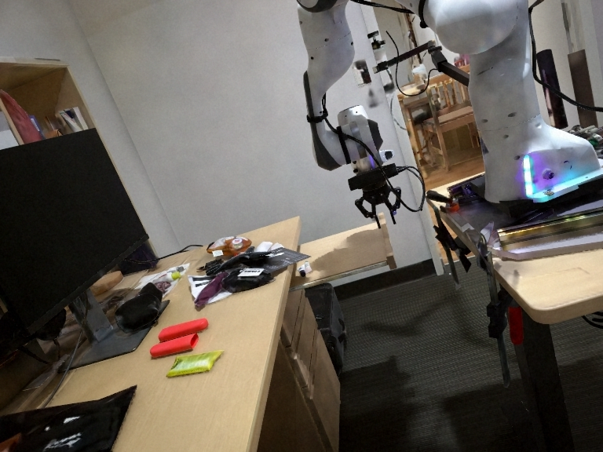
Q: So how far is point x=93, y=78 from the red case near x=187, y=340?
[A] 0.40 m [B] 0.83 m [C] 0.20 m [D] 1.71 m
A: D
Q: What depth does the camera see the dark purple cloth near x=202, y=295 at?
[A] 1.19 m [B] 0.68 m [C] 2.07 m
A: A
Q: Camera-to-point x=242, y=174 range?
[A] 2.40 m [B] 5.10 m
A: A
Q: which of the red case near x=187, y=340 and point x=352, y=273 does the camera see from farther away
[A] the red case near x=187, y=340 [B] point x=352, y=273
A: B
